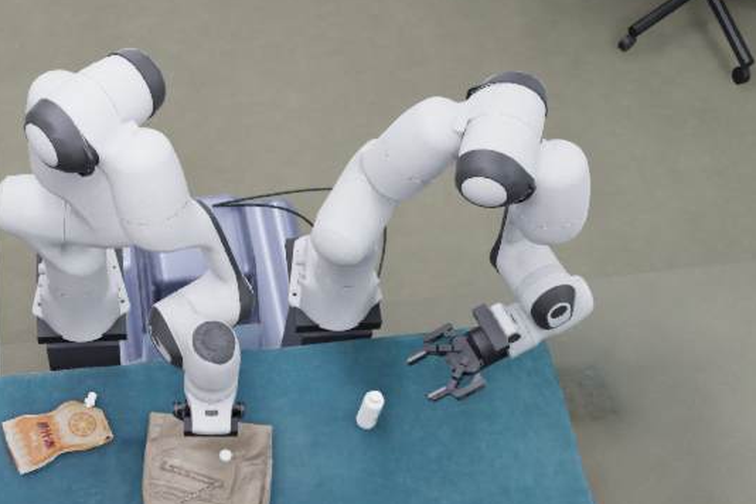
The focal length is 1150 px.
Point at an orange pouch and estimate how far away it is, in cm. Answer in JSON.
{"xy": [29, 438], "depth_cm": 210.5}
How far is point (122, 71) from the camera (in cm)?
160.0
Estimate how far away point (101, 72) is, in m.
1.593
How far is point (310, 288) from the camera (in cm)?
219.1
